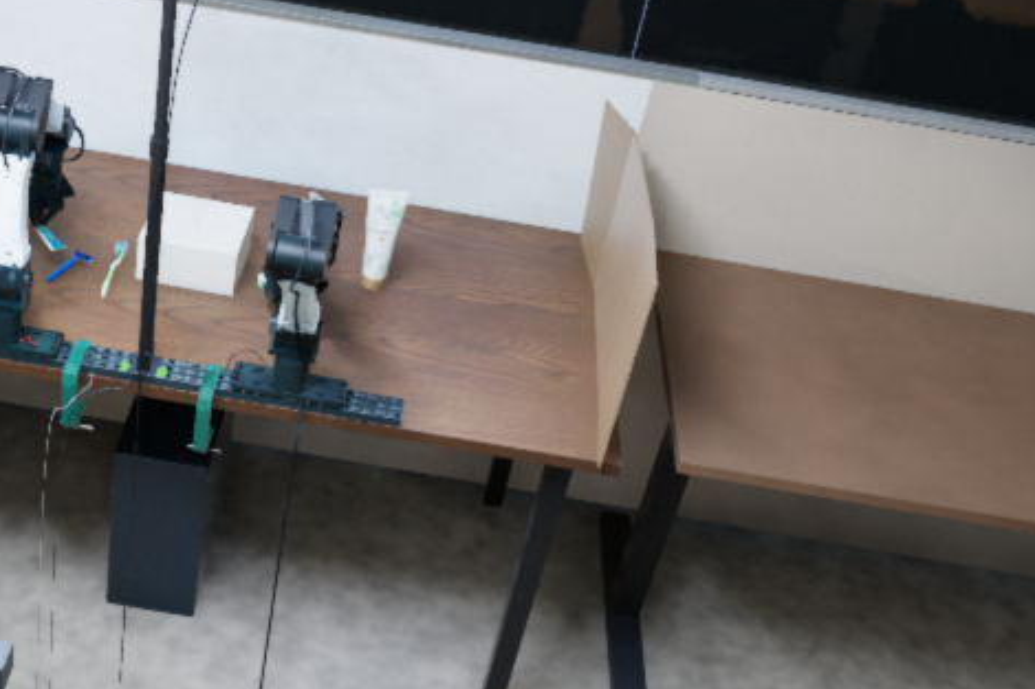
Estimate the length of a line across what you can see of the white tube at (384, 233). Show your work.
Actual size ≈ 17.9 cm
Opposite edges: (379, 279), (389, 191)
Apparent size = sqrt((389 - 379)^2 + (279 - 191)^2) = 89 px
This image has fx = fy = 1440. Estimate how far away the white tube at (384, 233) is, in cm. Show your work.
Depth = focal length * actual size / apparent size = 1440 * 17.9 / 89 = 289.6 cm
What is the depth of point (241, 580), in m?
3.185
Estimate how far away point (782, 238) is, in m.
3.098
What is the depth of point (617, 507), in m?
3.572
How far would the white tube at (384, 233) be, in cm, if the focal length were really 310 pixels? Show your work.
Depth = focal length * actual size / apparent size = 310 * 17.9 / 89 = 62.3 cm
